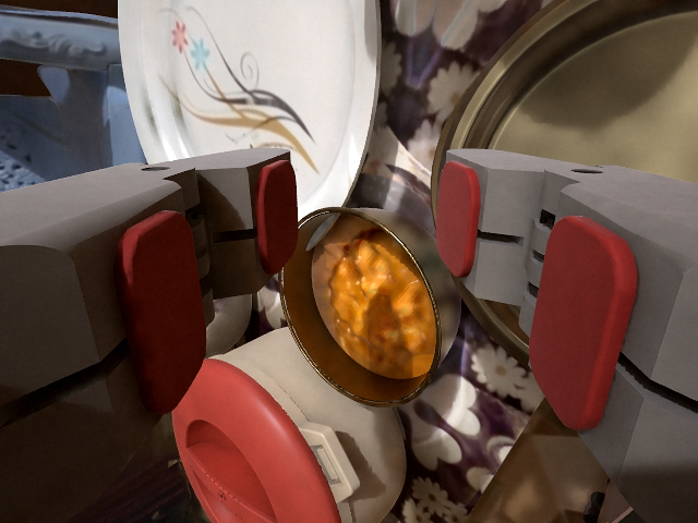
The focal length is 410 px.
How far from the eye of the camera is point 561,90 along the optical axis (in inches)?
5.70

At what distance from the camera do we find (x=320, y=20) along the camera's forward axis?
0.846ft

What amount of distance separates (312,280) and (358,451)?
12.0 centimetres

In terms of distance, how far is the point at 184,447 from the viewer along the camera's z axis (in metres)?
0.332

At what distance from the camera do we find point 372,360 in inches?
10.67

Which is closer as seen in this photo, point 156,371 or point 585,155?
point 156,371

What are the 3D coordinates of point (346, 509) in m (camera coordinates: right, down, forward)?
(-0.002, 0.154, 0.255)

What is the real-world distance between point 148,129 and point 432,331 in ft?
1.081

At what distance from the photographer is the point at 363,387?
0.872ft

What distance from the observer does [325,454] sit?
0.798 ft

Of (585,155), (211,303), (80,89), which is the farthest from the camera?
(80,89)

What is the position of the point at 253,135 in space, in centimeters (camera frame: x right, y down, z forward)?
(-7.7, -10.1, 33.0)

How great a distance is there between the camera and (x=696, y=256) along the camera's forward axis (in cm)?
4.3

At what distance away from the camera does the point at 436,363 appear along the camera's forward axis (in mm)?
208

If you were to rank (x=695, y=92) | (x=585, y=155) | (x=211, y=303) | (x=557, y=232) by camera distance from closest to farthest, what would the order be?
(x=557, y=232)
(x=211, y=303)
(x=695, y=92)
(x=585, y=155)

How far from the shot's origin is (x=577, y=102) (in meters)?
0.143

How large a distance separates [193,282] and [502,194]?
0.236ft

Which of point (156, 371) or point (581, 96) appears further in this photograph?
point (581, 96)

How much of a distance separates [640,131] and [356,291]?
0.171m

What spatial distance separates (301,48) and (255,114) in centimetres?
6.9

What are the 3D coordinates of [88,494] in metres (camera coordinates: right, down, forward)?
(-0.035, 0.031, 0.055)

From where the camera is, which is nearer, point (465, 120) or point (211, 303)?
point (211, 303)

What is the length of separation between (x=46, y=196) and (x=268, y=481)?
24.0 centimetres
